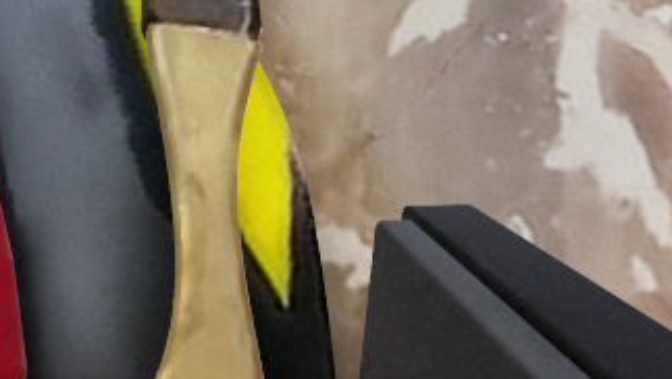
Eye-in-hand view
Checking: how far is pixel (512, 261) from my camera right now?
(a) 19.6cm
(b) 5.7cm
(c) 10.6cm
b

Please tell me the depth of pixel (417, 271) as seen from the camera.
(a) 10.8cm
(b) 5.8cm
b

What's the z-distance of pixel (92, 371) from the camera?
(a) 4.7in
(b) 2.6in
a

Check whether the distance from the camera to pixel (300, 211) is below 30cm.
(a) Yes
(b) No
a

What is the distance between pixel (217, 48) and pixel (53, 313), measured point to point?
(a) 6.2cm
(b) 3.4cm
a

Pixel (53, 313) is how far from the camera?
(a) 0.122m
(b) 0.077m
a

